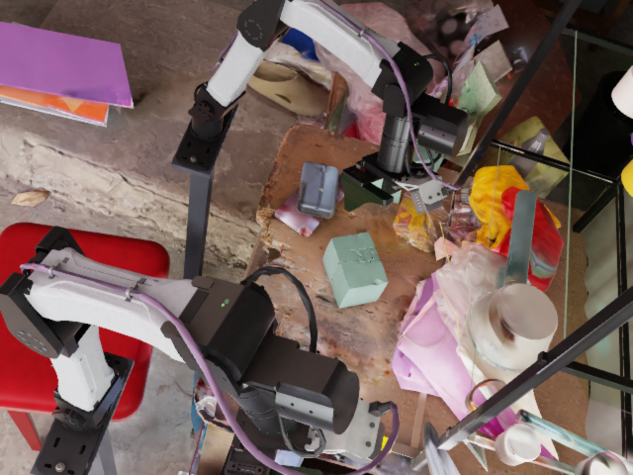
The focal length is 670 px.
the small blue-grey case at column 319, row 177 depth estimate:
1.34 m
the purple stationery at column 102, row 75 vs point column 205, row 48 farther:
point column 205, row 48
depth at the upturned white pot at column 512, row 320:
1.00 m
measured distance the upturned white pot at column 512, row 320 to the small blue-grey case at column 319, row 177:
0.51 m
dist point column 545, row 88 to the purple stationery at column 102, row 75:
1.35 m
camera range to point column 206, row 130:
1.35 m
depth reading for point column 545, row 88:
2.10 m
